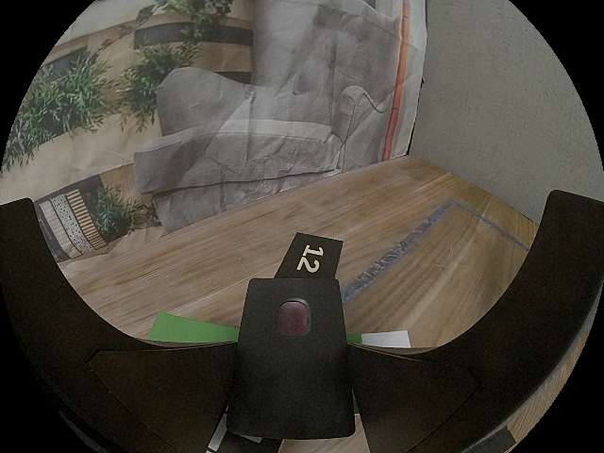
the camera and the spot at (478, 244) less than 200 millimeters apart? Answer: No.
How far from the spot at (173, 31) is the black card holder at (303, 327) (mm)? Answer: ~354 millimeters.
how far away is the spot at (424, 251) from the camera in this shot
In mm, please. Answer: ~299 millimeters.
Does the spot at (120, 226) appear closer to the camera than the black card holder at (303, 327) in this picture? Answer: No.
